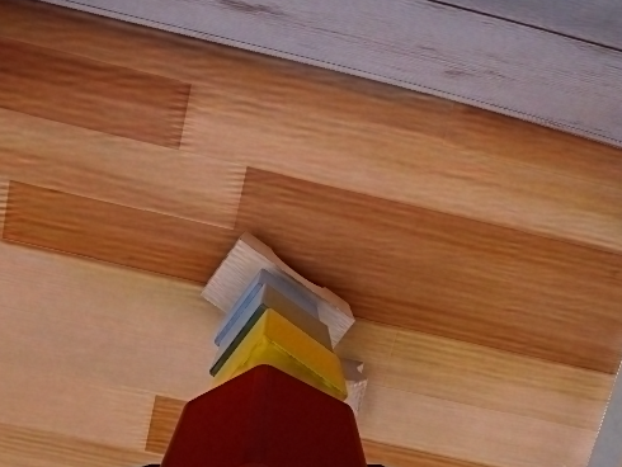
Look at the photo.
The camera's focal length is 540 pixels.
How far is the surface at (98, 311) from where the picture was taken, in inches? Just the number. 10.1
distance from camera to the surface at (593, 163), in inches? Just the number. 10.1
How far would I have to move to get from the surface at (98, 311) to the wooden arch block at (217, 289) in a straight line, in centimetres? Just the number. 7.1
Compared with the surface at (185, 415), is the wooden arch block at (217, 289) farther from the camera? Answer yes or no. yes
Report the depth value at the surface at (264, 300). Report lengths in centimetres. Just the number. 17.5
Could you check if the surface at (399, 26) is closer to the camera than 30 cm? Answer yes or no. yes
